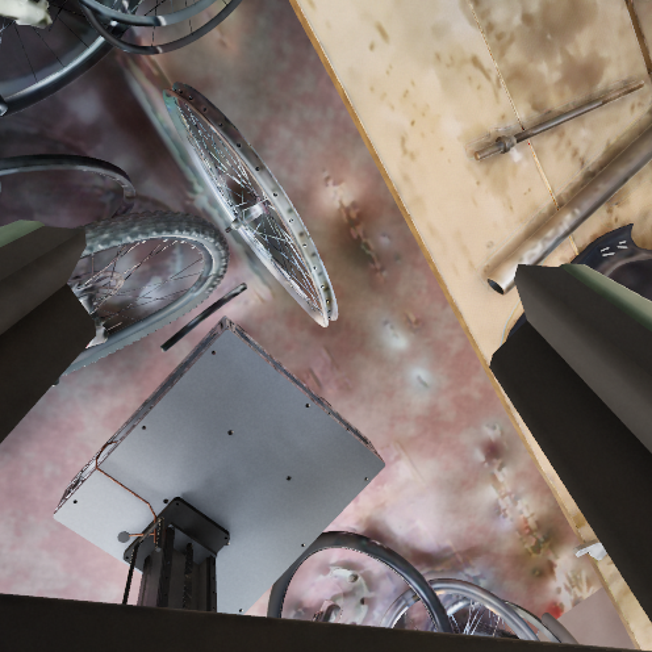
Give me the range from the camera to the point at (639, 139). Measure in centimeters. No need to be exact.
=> 49 cm
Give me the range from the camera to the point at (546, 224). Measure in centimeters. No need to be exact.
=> 49 cm
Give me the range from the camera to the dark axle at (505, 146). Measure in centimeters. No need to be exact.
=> 46 cm
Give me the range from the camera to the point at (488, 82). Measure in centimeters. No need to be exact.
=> 46 cm
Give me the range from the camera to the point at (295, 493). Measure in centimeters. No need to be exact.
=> 117 cm
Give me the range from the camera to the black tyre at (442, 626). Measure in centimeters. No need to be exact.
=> 144 cm
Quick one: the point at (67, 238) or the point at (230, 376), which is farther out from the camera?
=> the point at (230, 376)
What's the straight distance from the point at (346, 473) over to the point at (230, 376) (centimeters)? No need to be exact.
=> 38 cm
